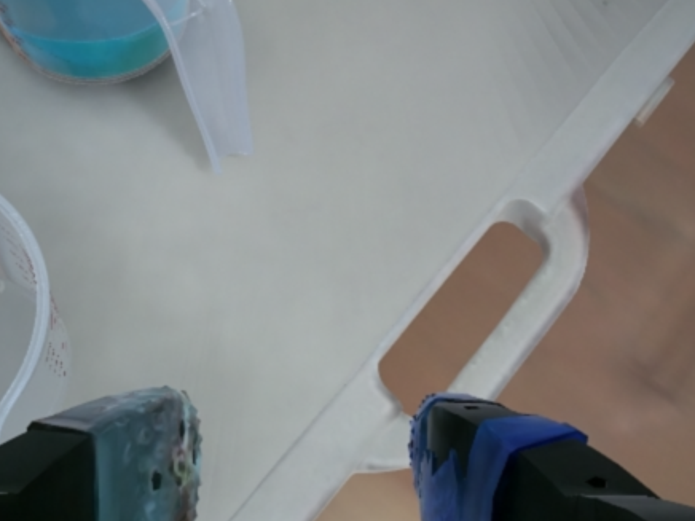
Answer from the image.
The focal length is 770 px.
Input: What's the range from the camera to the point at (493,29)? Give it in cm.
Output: The point at (493,29) sits about 35.5 cm away.
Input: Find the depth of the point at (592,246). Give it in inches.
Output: That's 22.5 in.
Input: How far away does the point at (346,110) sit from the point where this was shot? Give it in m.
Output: I'd estimate 0.331 m.
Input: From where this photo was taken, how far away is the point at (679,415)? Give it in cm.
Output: Roughly 53.5 cm from the viewpoint.
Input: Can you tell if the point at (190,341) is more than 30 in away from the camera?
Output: no
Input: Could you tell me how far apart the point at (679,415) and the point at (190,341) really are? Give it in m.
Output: Somewhere around 0.386 m.
